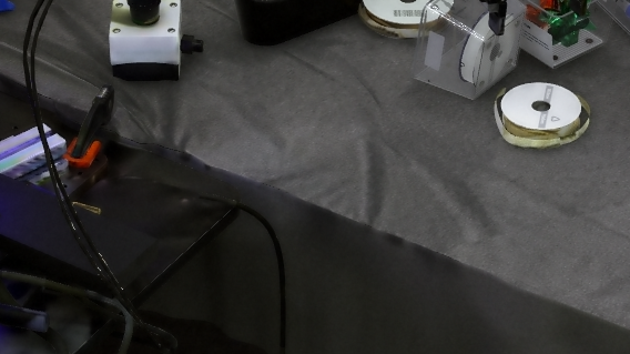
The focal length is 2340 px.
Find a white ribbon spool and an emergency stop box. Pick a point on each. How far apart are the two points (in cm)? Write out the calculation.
White ribbon spool: pixel (554, 124), depth ≈ 238.5 cm
Emergency stop box: pixel (143, 52), depth ≈ 244.7 cm
Gap across the image ≈ 43.2 cm
Depth gap = 244.7 - 238.5 = 6.2 cm
Distance = sqrt(gap across the image^2 + depth gap^2) = sqrt(43.2^2 + 6.2^2) = 43.6 cm
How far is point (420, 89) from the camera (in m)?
2.466
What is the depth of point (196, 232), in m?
2.284
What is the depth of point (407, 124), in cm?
241.8
